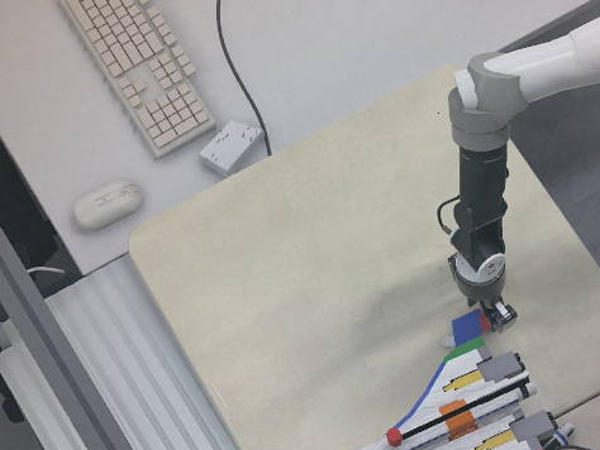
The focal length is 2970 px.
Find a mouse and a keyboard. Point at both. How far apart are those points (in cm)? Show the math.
Mouse: at (127, 197), depth ≈ 476.6 cm
Keyboard: at (161, 114), depth ≈ 483.4 cm
Gap in the image plane ≈ 14.5 cm
Depth gap = 483.4 − 476.6 = 6.8 cm
Total distance = √(gap in the image plane² + depth gap²) = √(14.5² + 6.8²) = 16.0 cm
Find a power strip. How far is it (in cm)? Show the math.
Pixel: (233, 137)
Edge pixels: (211, 166), (247, 125)
Apparent size = √((247 − 211)² + (166 − 125)²) = 55 px
Physical size ≈ 9.0 cm
Depth = focal length × physical size / apparent size = 2970 × 9.0 / 55 = 486.0 cm
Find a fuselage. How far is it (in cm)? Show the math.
Pixel: (429, 436)
Edge pixels: (437, 410), (450, 441)
Apparent size = √((450 − 437)² + (441 − 410)²) = 34 px
Physical size ≈ 5.0 cm
Depth = focal length × physical size / apparent size = 2970 × 5.0 / 34 = 436.8 cm
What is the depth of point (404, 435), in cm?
428.7
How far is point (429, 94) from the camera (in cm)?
469.2
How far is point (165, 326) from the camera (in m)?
4.594
